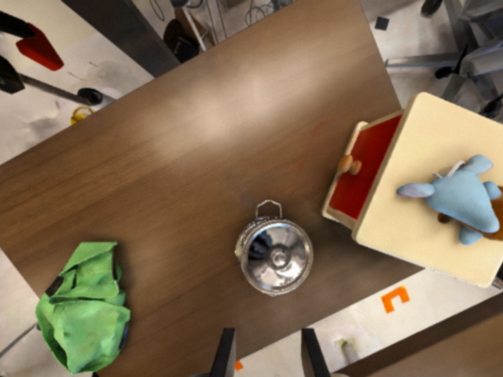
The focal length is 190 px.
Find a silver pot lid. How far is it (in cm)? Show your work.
Pixel: (273, 243)
Edge pixels: (276, 219), (276, 294)
Size in pixels = 294 - 219 = 75 px
True size ~ 9.9 cm
Depth = focal length * true size / size in pixels = 190 * 9.9 / 75 = 25.1 cm
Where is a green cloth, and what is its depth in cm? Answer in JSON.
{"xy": [96, 316], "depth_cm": 27.2}
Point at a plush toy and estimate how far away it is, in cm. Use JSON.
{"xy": [501, 206], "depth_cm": 14.5}
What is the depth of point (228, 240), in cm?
29.1
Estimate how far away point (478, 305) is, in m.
0.187
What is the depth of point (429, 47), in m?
0.912
